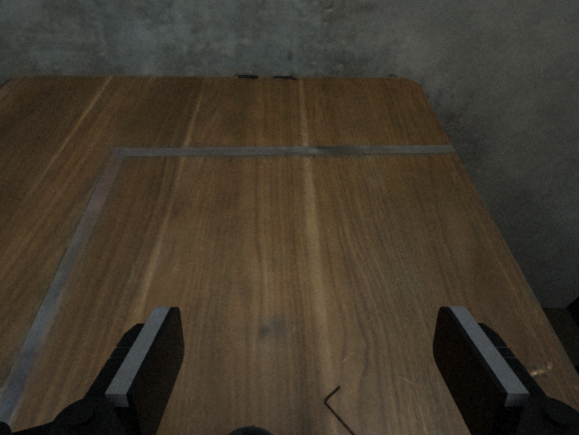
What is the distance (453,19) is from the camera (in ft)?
2.044

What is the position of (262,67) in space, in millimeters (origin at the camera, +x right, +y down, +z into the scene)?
(-50, -275, 678)

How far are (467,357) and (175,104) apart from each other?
603 millimetres

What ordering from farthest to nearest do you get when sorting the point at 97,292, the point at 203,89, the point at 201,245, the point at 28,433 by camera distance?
the point at 203,89
the point at 201,245
the point at 97,292
the point at 28,433

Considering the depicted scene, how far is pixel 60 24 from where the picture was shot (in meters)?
0.618

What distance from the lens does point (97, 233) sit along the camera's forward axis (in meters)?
0.417

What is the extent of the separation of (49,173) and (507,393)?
0.548 meters

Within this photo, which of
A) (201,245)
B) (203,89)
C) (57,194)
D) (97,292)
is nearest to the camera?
(97,292)

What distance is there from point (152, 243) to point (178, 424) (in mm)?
190

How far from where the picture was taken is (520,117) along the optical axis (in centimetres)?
76.4

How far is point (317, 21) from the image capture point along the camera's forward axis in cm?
62.1

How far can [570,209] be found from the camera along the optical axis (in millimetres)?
972

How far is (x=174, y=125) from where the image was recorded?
0.567 m

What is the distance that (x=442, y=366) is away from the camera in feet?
0.390

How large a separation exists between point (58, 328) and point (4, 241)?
14.2 cm

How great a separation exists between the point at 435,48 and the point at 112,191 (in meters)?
0.586

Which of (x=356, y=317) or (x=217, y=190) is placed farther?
(x=217, y=190)

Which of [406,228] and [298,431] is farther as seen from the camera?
[406,228]

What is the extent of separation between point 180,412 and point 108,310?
12.3cm

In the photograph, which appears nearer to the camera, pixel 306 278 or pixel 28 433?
pixel 28 433

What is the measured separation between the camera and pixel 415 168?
50.9 cm

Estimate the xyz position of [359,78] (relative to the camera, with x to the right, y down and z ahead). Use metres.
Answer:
(0.131, -0.258, 0.686)

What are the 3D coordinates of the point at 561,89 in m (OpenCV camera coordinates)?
(0.531, -0.251, 0.720)
